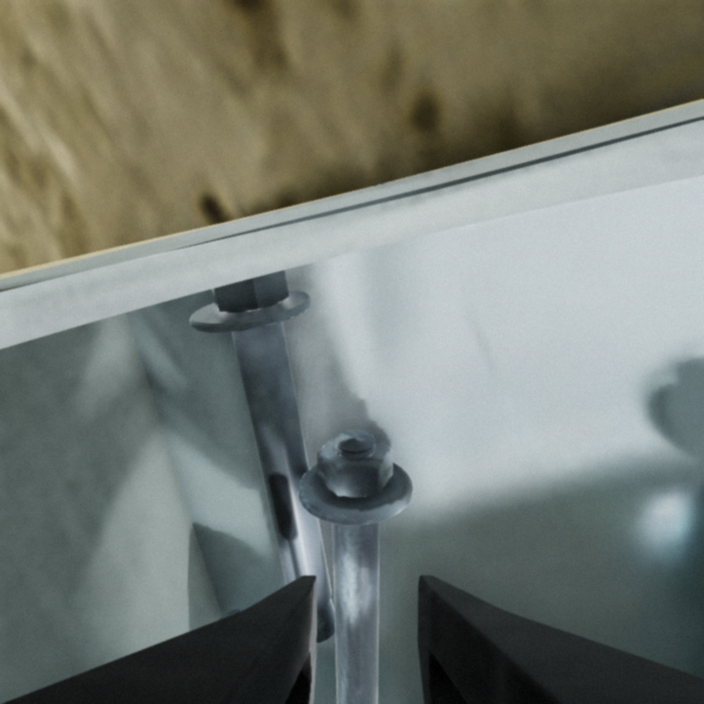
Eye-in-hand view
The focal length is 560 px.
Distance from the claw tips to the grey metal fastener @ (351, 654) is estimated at 2.1 cm.
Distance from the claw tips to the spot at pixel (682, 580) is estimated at 6.4 cm.
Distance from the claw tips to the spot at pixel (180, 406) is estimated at 5.8 cm.
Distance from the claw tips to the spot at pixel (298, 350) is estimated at 5.2 cm.
